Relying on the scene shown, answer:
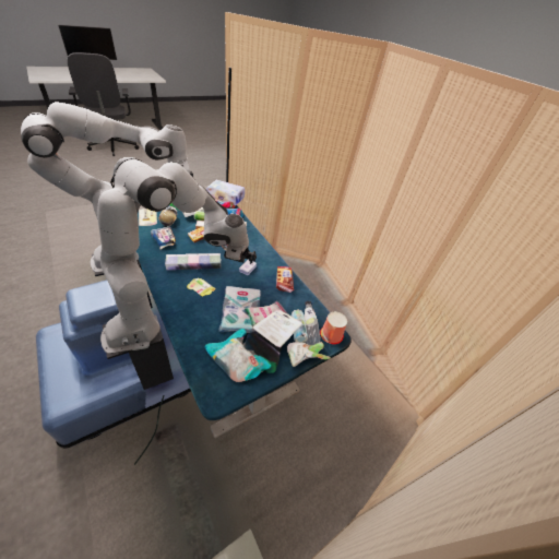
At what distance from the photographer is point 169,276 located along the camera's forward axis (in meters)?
1.54

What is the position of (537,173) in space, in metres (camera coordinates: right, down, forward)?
(0.962, -0.397, 1.133)

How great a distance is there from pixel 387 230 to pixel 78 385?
195.2cm

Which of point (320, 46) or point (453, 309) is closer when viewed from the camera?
point (453, 309)

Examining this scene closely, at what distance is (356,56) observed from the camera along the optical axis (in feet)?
6.02

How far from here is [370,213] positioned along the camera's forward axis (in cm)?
214.6

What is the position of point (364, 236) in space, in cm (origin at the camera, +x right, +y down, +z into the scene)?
(63.0, -32.1, 226.1)

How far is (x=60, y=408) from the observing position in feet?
4.45

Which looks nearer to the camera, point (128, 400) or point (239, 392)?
point (239, 392)

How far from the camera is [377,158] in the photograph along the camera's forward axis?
78.37 inches

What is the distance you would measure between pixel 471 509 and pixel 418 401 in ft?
5.64

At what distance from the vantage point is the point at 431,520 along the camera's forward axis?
435mm

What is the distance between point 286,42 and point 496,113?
134.9 centimetres

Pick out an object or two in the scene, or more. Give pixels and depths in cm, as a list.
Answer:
- long box (210, 258): 161.1 cm
- clear bottle (312, 333): 130.0 cm
- chocolate snack box (283, 272): 159.6 cm

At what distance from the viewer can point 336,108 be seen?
2045 mm

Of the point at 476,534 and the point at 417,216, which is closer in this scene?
the point at 476,534

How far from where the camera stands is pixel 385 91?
1.83m

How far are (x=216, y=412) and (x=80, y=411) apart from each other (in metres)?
0.74
